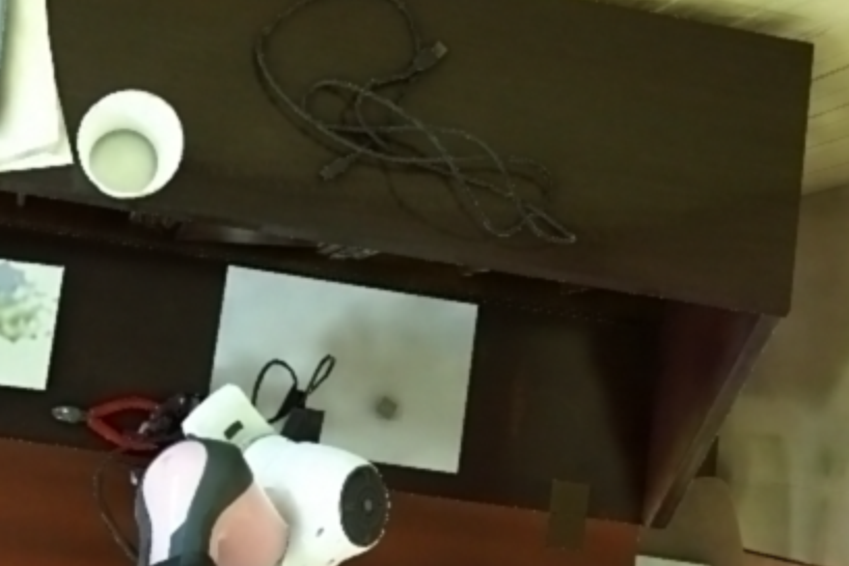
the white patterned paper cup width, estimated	0.09m
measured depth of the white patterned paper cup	1.35m
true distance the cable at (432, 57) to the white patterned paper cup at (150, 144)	0.28m
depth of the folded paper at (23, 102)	1.34m
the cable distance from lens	1.41m
